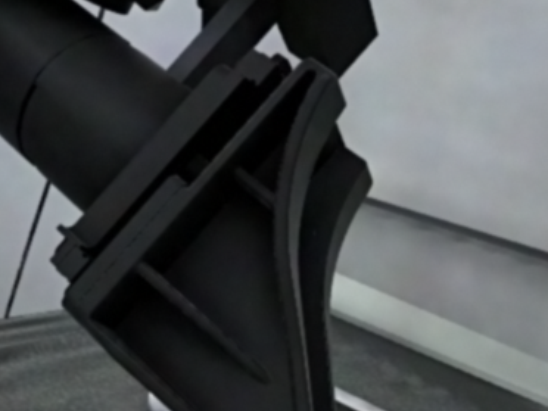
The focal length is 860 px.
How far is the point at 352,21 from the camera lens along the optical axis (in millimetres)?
321

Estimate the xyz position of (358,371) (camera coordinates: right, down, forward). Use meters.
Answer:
(0.066, 0.130, 0.671)

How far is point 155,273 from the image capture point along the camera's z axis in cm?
23.7

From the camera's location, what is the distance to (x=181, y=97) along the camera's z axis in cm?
27.9

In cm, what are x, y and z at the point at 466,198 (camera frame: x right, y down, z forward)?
(15.1, -0.5, 70.2)

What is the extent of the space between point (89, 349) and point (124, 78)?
15.56 inches

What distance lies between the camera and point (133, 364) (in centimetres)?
23.1

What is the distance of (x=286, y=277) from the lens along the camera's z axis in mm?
235

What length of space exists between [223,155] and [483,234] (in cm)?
49.0

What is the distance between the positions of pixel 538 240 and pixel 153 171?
476mm

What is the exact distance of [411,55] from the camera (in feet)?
2.375

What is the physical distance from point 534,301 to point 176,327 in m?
0.491

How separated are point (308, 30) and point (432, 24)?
422 mm

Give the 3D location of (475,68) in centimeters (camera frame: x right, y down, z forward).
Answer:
(15.3, -10.4, 68.8)

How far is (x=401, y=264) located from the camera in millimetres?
754

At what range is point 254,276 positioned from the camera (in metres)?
0.245

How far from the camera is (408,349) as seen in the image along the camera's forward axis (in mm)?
732

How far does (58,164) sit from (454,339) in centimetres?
50.4
